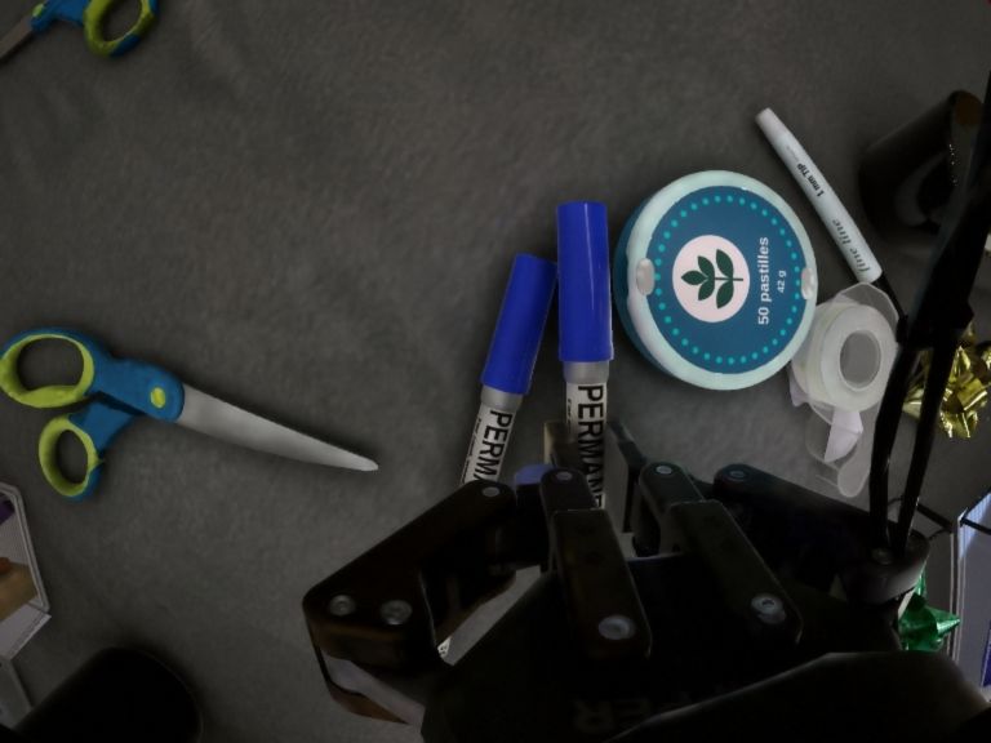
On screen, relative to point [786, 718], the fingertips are higher.
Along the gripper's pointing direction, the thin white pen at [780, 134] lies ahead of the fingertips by 2.9 cm.
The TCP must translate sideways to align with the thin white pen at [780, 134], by 8.3 cm to the right.
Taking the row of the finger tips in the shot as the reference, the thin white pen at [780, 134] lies above it.
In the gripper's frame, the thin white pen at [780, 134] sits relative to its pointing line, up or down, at 11.5 cm up.
